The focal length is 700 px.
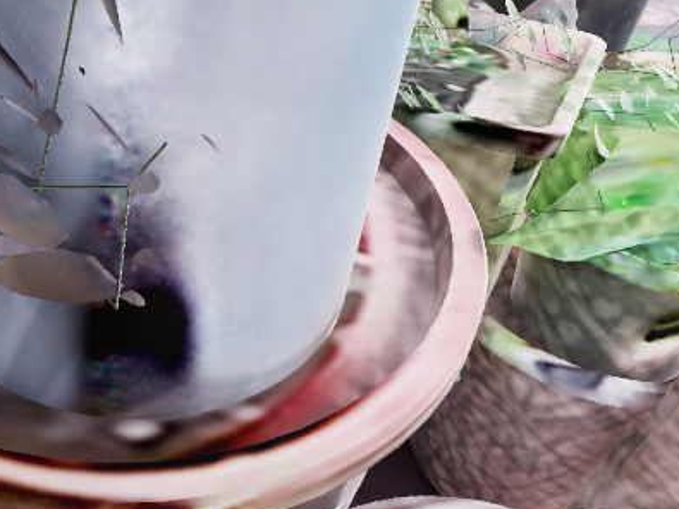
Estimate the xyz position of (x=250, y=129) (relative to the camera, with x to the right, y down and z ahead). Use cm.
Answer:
(-2.1, -2.9, 15.8)

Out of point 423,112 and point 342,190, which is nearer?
point 342,190

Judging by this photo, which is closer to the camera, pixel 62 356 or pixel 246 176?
pixel 246 176

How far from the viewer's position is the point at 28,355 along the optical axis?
0.628 feet

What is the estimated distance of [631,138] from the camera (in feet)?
1.243

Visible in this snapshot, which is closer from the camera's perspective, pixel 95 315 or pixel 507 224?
pixel 95 315

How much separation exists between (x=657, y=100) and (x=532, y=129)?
88 mm

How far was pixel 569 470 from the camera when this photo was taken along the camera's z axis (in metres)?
0.492

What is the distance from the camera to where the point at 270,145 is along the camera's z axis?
0.539 ft

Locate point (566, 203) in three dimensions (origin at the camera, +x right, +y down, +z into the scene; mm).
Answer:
(111, -29, 384)

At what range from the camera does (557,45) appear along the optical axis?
1.588 feet

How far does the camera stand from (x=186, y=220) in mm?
167

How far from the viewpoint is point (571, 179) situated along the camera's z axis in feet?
1.326

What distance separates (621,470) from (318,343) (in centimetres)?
27.3

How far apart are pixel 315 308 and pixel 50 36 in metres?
0.116

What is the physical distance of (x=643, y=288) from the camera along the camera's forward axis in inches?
16.19

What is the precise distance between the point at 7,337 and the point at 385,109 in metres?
0.126

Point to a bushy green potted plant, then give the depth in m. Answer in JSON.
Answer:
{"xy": [624, 219], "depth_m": 0.382}
